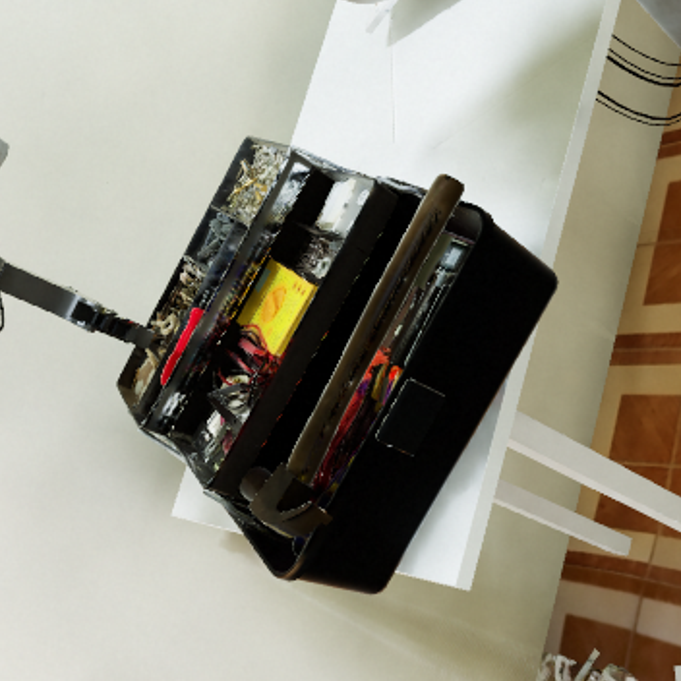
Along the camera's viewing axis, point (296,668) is 123cm out.
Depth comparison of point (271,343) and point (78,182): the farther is point (78,182).
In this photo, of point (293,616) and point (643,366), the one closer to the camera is point (293,616).
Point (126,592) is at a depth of 109cm.
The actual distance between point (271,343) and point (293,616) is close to 55cm.
